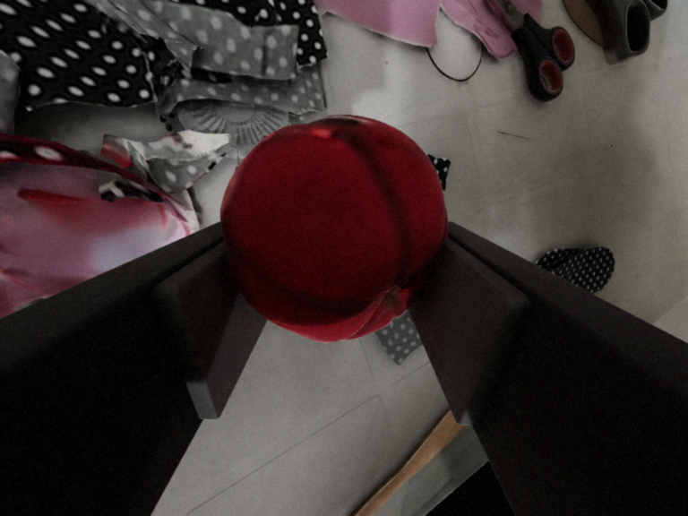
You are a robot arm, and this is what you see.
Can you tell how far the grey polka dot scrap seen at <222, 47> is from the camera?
roughly 97 millimetres
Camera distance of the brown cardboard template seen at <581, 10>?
roughly 202 millimetres
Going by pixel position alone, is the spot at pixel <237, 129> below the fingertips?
no
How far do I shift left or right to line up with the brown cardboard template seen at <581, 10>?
right by 219 millimetres
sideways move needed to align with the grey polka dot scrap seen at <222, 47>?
left by 54 millimetres
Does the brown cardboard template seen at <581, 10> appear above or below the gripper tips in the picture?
above
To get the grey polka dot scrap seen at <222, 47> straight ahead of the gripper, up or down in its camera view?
up
